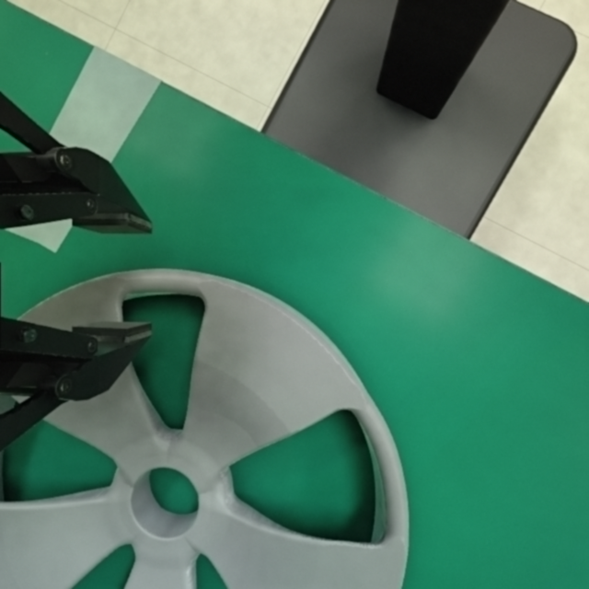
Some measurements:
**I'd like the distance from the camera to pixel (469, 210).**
77.6 cm

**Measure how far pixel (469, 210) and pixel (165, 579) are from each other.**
83.4 cm

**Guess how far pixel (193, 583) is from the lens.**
21.3 cm

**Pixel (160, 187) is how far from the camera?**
23.7 cm

